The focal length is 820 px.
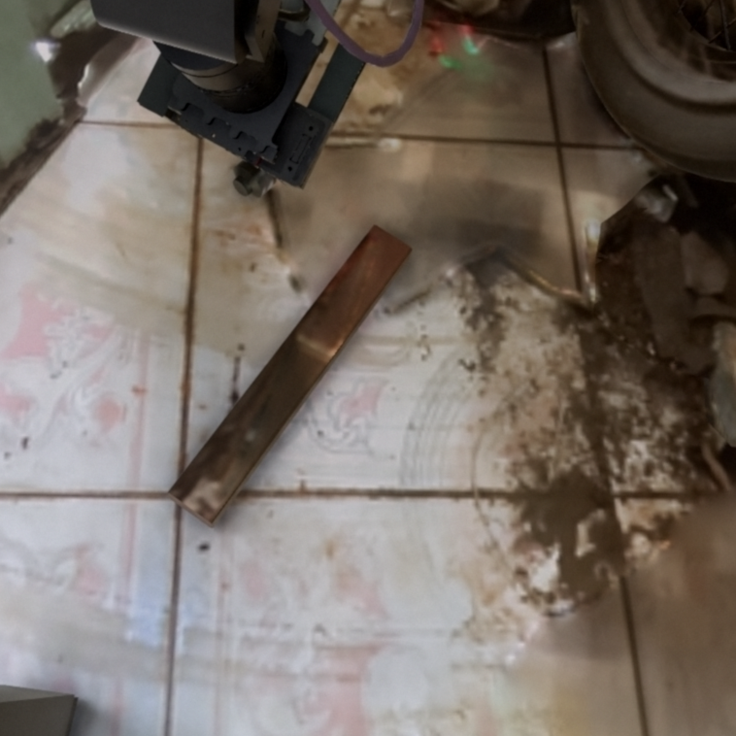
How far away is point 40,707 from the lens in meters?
0.412

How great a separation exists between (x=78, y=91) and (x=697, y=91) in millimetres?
467

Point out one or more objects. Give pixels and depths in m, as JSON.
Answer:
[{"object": "brown bar", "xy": [305, 367], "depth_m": 0.577}]

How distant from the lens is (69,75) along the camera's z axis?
60.3 centimetres

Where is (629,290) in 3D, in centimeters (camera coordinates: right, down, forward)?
(20.8, -6.2, 65.9)

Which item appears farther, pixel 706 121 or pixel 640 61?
pixel 640 61

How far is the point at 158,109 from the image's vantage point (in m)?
0.549

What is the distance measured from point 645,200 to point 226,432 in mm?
381

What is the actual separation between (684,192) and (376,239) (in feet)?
0.854

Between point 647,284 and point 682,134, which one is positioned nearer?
point 682,134

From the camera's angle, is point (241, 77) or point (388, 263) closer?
point (241, 77)

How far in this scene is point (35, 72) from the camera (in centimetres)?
56.1

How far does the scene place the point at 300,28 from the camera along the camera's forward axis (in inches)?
20.39

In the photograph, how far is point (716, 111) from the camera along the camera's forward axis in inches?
22.58

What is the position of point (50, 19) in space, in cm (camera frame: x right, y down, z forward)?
(-21.8, -23.9, 54.7)

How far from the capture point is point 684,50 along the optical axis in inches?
24.56

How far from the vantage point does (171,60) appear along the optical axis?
0.420m

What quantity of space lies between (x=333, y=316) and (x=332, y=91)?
156 millimetres
